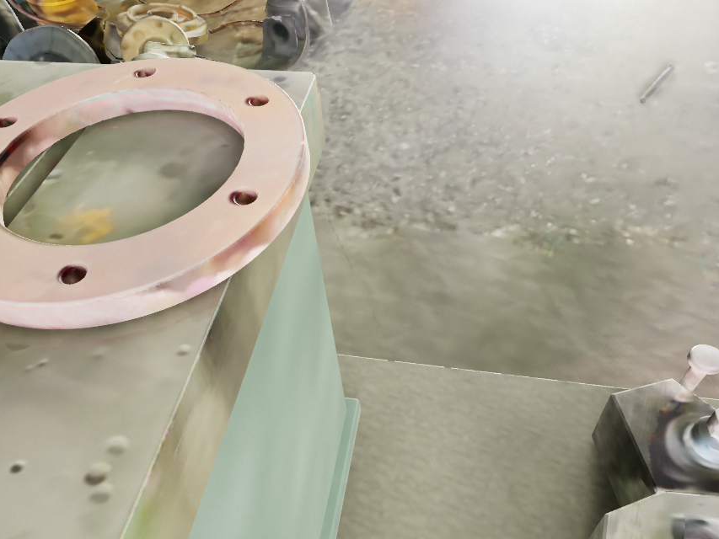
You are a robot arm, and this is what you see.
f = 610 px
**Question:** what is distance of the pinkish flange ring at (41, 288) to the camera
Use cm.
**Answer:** 34.9 cm.

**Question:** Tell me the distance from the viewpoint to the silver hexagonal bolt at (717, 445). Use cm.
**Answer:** 72.5 cm.

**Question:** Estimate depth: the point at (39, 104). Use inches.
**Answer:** 18.9 in.

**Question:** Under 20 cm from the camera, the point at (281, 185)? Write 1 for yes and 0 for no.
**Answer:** 0

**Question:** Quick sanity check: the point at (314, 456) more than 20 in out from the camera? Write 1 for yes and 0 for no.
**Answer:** 1

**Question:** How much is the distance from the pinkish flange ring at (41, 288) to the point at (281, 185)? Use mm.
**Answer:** 152 mm.

